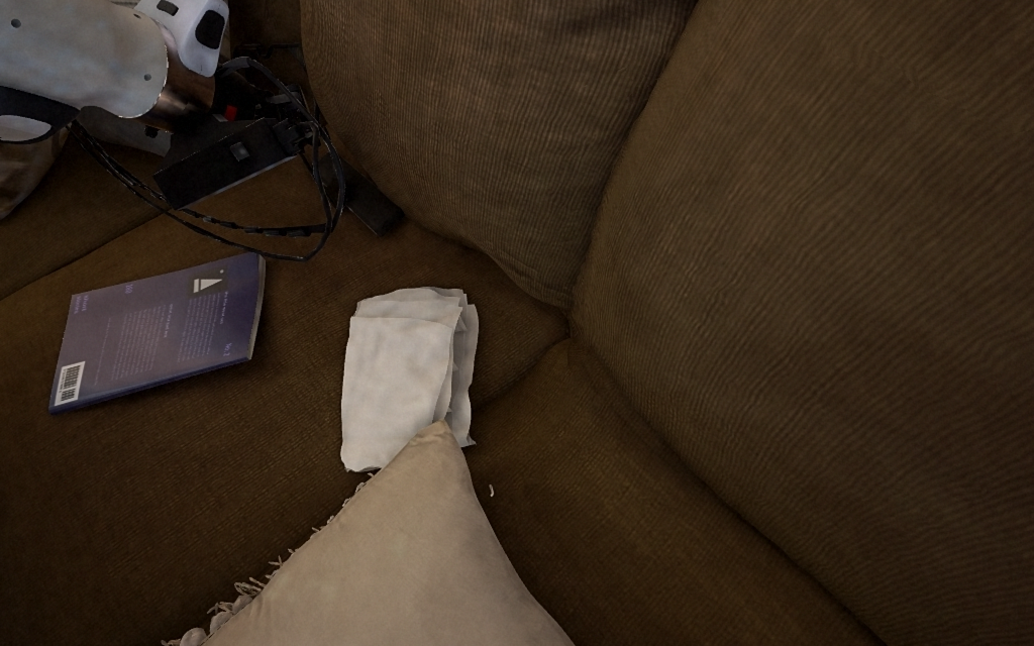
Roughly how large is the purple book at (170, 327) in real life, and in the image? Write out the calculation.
Physical size: about 24.0 cm
Edge pixels: (59, 356), (261, 305)
Size in pixels = sqrt((261 - 59)^2 + (356 - 305)^2) = 208 px
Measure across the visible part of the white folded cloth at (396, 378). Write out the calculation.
Physical size: about 14.0 cm
Edge pixels: (343, 378), (471, 380)
Size in pixels = sqrt((471 - 343)^2 + (380 - 378)^2) = 128 px
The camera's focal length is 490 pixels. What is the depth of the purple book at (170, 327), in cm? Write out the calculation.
Distance from the camera = focal length * physical size / size in pixels = 490 * 24.0 / 208 = 56.5 cm
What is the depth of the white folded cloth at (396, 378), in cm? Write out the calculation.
Distance from the camera = focal length * physical size / size in pixels = 490 * 14.0 / 128 = 53.6 cm
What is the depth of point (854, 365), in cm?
25.0
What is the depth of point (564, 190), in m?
0.429
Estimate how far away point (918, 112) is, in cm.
20.8
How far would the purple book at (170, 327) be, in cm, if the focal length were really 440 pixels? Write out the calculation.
Distance from the camera = focal length * physical size / size in pixels = 440 * 24.0 / 208 = 50.8 cm
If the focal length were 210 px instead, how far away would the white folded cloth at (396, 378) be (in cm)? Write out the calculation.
Distance from the camera = focal length * physical size / size in pixels = 210 * 14.0 / 128 = 23.0 cm
